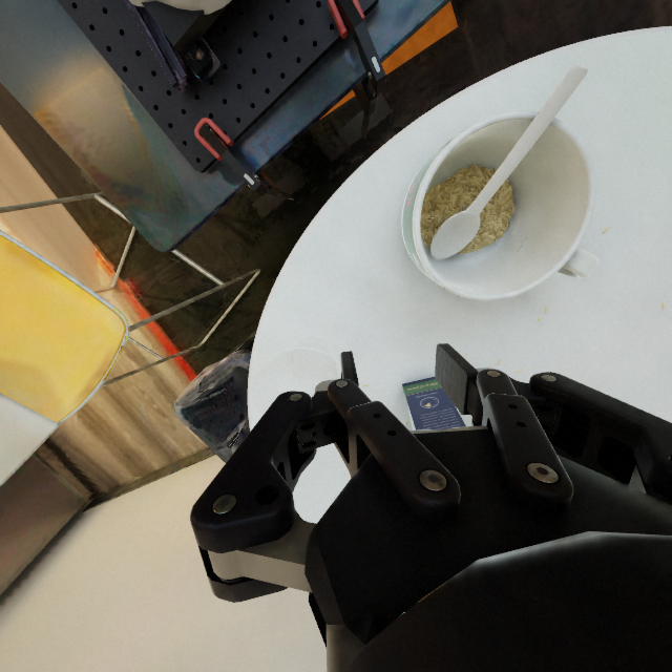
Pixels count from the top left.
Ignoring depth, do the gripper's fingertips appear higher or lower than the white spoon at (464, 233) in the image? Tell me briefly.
In the image, the gripper's fingertips appear lower than the white spoon at (464, 233).

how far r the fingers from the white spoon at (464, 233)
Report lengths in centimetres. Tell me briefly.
Close to 16.0 cm.

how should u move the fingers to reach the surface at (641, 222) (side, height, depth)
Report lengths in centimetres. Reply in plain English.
25.3 cm to the right, 7.6 cm up and 13.3 cm forward from the fingertips.

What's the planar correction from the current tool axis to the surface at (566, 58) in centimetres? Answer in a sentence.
Slide 15.3 cm to the right and 19.7 cm up.

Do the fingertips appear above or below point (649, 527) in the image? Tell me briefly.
The fingertips appear above point (649, 527) in the image.

